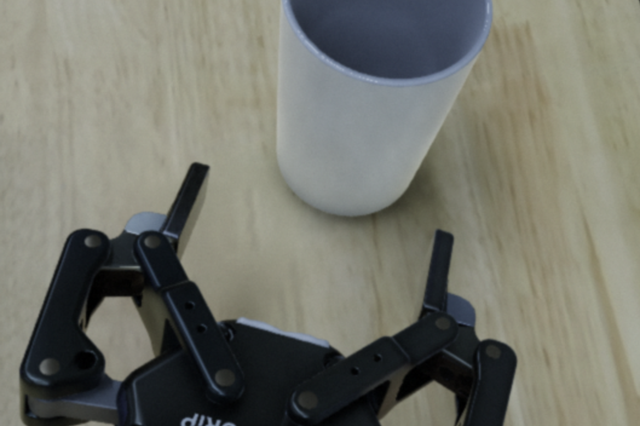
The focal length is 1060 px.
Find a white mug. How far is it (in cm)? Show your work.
Pixel: (390, 85)
Edge pixels: (278, 50), (464, 81)
Size in the image = √((464 - 278)² + (81 - 50)²) = 189 px
Physical size ≈ 7.5 cm
Depth = focal length × physical size / size in the image = 1060 × 7.5 / 189 = 42.1 cm
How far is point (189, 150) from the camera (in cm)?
50.7
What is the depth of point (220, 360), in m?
0.32
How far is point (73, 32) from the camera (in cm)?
53.3
